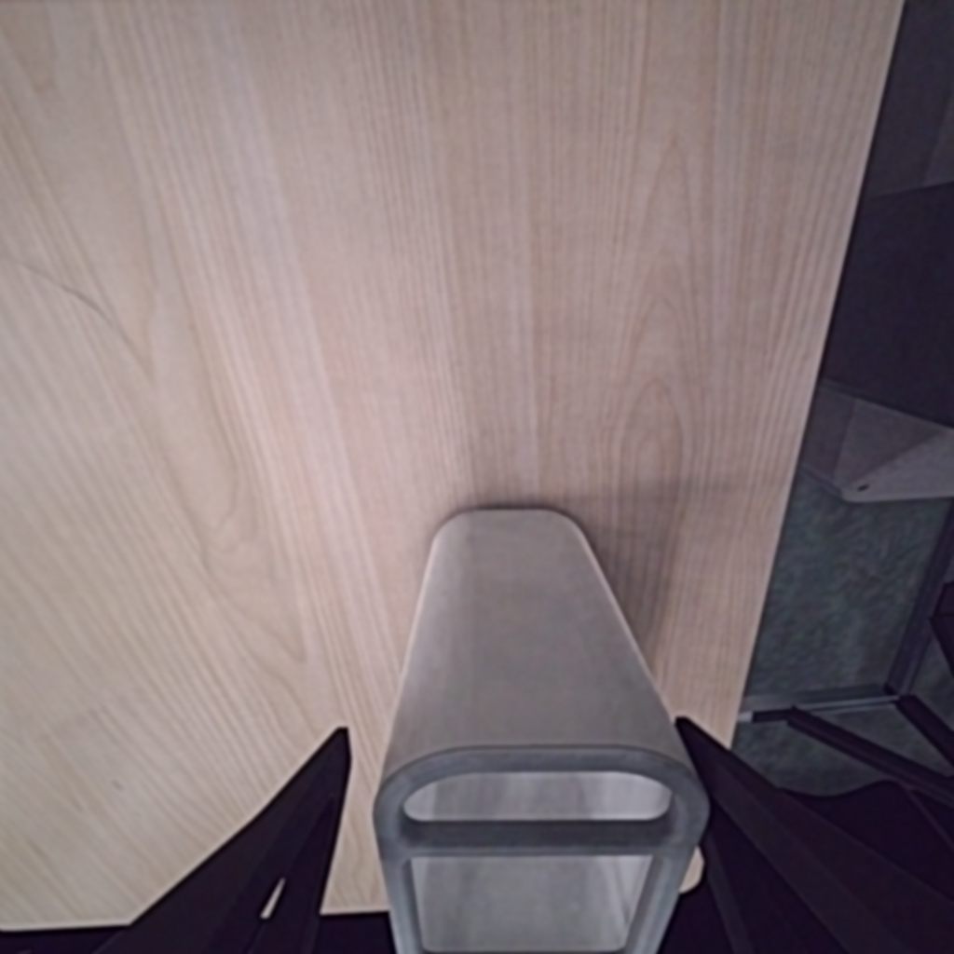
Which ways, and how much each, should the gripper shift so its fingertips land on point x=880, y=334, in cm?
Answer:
Relative to the jaws and in their own frame, point x=880, y=334 is 24.0 cm right, 10.5 cm up and 18.9 cm forward.
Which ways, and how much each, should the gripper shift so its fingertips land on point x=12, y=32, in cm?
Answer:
Relative to the jaws and in their own frame, point x=12, y=32 is 14.5 cm left, 18.9 cm up and 7.1 cm forward.
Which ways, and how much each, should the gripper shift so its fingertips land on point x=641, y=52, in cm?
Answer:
Relative to the jaws and in their own frame, point x=641, y=52 is 4.0 cm right, 18.5 cm up and 7.2 cm forward.
